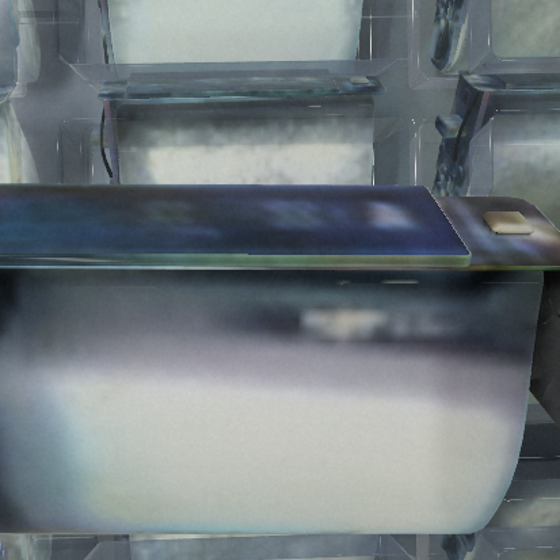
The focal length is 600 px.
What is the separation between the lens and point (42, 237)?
60 millimetres

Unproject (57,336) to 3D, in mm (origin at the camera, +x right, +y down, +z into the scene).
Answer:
(-25, 6, 64)

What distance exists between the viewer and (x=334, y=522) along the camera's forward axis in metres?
0.078

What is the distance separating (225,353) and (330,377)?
12 mm

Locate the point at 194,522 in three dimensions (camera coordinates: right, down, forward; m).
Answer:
(-0.011, 0.031, 0.076)

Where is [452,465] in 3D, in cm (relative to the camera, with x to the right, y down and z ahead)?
(2.0, 2.2, 7.3)

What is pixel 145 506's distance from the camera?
0.072m

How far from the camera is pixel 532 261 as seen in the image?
6.3cm

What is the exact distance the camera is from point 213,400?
0.067m

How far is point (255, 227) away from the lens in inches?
2.51

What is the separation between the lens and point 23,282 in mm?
63

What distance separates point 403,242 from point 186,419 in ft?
0.101

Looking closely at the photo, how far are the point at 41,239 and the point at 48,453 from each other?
2.5 centimetres

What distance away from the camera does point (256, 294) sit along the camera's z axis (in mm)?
66

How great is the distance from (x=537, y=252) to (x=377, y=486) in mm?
32

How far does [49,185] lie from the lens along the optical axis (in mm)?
70
